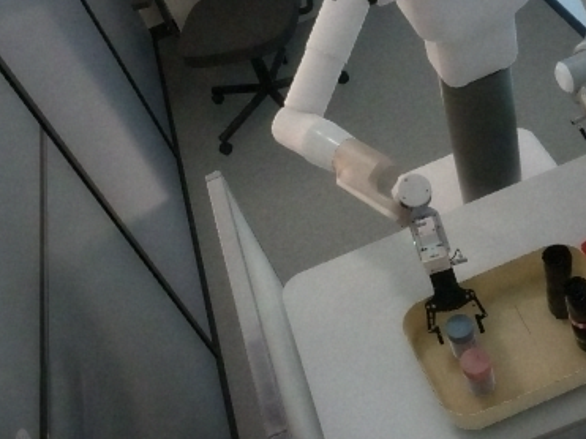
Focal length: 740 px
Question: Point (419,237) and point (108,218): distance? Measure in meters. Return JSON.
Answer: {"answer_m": 0.91}

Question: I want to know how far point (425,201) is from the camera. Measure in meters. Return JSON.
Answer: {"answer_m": 1.29}

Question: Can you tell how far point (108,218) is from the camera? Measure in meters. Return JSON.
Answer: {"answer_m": 1.90}

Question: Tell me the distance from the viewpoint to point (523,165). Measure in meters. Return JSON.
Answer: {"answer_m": 2.24}

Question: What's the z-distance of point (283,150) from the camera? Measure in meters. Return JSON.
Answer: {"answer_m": 3.05}

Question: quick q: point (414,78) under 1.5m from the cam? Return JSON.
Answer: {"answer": false}

